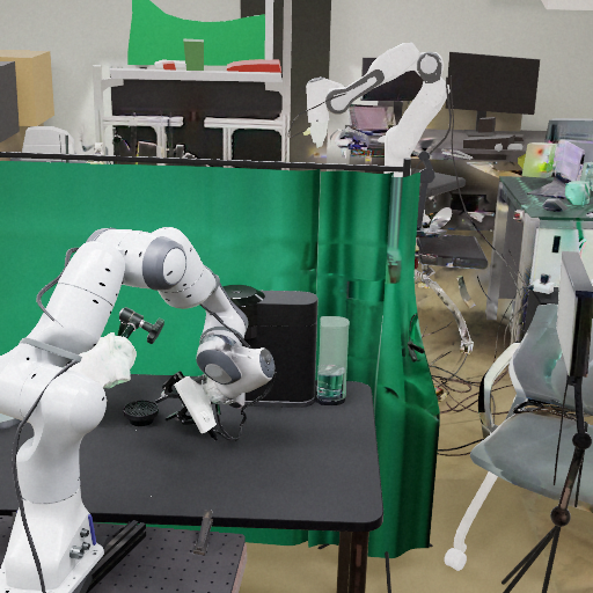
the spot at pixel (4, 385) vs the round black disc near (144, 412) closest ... spot at pixel (4, 385)
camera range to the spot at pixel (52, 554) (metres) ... 1.7
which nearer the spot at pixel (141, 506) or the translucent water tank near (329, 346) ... spot at pixel (141, 506)
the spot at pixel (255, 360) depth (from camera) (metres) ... 2.1
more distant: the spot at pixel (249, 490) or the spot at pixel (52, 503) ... spot at pixel (249, 490)
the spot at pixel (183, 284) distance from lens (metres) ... 1.9
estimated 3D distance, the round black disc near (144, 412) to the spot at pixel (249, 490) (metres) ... 0.4
